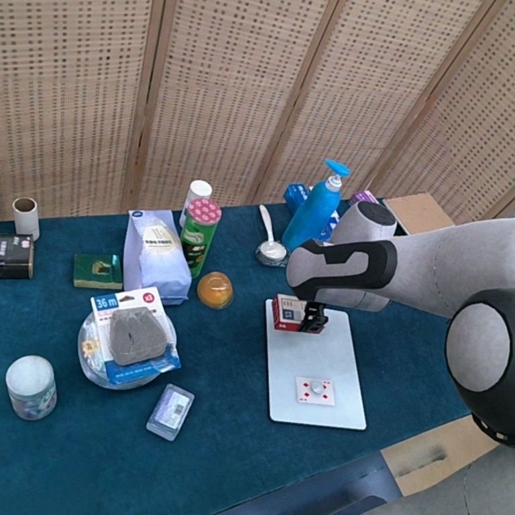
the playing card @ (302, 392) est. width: 5.7 cm
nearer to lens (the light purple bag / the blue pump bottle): the light purple bag
